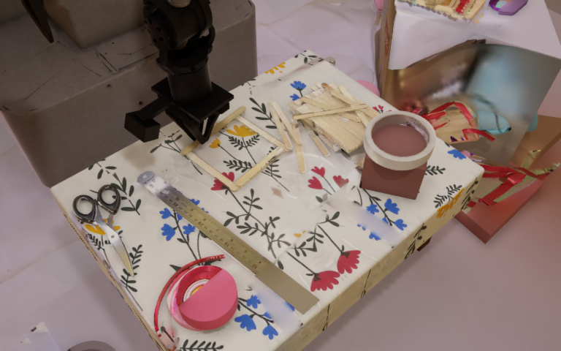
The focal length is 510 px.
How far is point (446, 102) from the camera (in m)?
1.019
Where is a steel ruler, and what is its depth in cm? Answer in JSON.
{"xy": [275, 276], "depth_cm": 64.9}
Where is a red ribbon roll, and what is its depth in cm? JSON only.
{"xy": [201, 286], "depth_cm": 60.2}
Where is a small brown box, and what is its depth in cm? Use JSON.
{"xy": [410, 178], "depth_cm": 69.8}
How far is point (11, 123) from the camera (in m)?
0.813
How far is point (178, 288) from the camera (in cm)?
60.0
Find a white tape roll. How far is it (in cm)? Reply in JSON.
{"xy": [419, 121], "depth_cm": 71.0}
